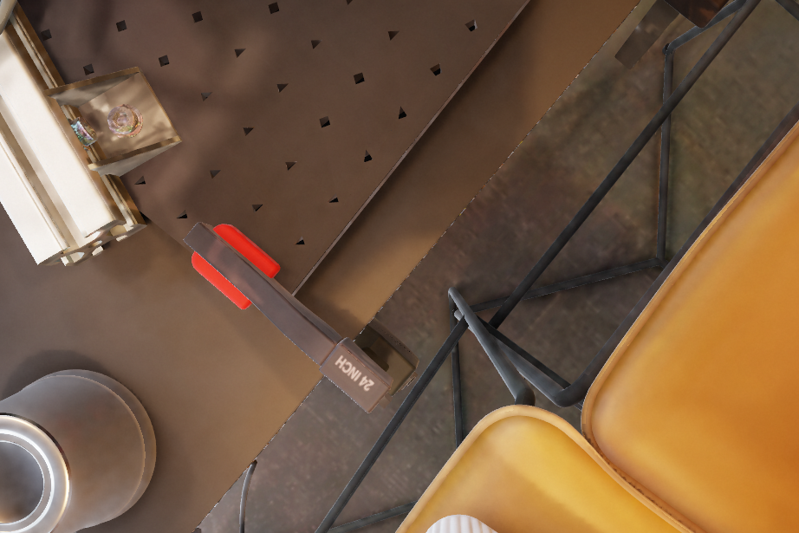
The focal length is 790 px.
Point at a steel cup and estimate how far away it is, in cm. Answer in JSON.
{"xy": [14, 480], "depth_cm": 32.0}
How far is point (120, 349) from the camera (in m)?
0.386
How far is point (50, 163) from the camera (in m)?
0.330
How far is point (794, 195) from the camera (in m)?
0.396
